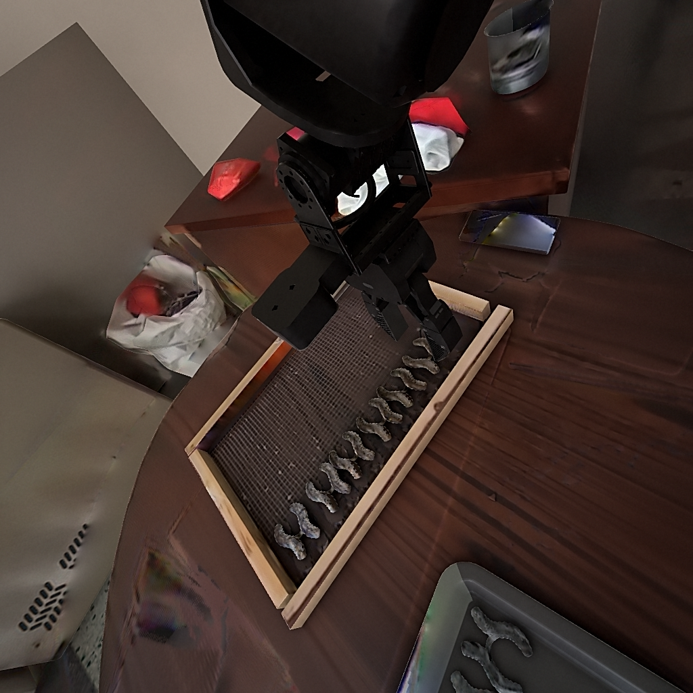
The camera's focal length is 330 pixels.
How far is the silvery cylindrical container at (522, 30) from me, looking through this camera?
21.0 inches
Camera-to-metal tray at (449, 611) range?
11.7 inches
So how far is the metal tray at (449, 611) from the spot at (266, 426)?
12.8 inches
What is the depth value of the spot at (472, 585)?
11.9 inches
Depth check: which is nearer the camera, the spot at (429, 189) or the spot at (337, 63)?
the spot at (337, 63)
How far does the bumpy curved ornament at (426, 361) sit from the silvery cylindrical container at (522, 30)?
22.3 inches
